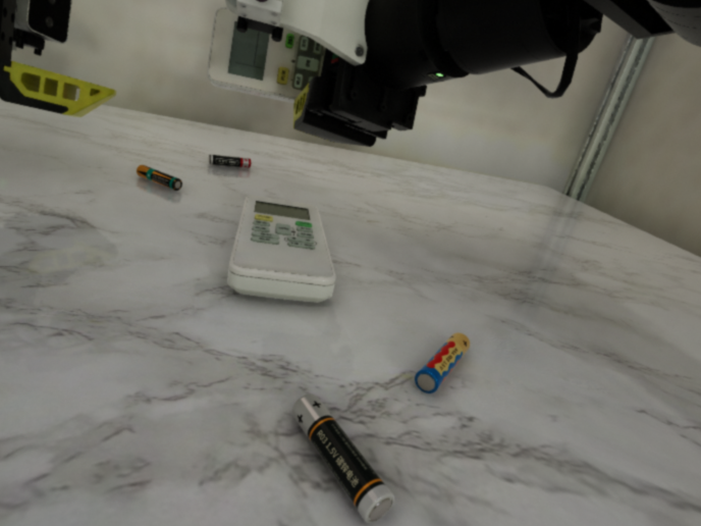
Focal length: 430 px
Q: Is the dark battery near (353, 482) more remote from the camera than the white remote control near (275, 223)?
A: nope
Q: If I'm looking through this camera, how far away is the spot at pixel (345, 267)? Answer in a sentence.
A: I'd estimate 28.0 cm.
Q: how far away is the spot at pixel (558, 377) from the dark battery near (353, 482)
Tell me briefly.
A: About 13.5 cm.
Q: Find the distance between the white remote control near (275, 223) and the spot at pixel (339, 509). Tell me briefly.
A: roughly 18.6 cm
